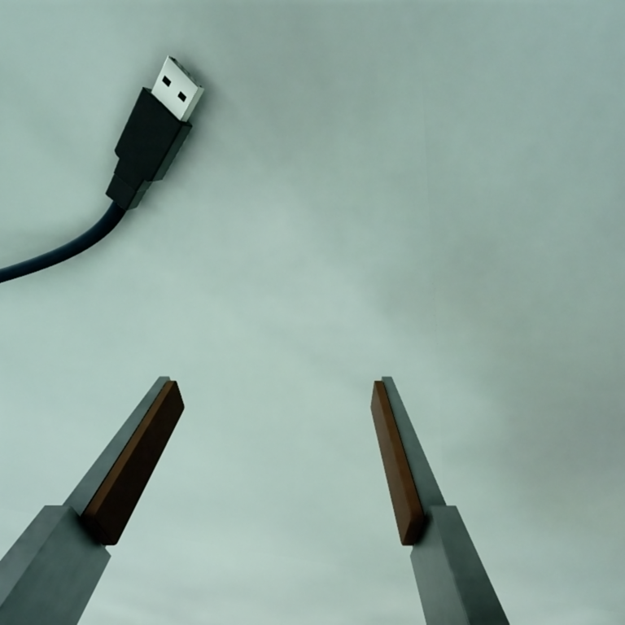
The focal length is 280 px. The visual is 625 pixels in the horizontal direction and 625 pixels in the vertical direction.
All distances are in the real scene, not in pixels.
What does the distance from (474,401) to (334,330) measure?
0.10m

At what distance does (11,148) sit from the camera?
0.11 m

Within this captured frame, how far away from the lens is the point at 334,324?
15.0 cm

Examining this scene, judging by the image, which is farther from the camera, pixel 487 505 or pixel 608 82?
pixel 487 505

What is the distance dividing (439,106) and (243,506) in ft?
1.04

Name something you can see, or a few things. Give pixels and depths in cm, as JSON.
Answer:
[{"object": "usb plug", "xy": [178, 95], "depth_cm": 9.4}, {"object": "black usb cable", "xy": [36, 266], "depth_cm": 12.5}]

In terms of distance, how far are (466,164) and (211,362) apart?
0.16 meters

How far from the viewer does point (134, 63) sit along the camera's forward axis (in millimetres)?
98

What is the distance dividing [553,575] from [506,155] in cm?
44.2

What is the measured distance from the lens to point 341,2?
3.44 inches

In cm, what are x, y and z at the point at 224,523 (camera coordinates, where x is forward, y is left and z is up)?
(28.1, 8.8, -21.0)

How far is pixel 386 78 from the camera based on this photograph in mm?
97

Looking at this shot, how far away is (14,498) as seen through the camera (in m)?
0.28

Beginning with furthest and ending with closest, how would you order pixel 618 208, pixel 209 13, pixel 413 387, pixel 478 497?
pixel 478 497 > pixel 413 387 > pixel 618 208 > pixel 209 13

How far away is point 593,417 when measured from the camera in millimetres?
177

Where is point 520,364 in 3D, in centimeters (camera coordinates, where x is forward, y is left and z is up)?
(15.8, -11.7, -2.9)

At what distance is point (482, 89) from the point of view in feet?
0.32

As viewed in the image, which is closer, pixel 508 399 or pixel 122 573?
pixel 508 399
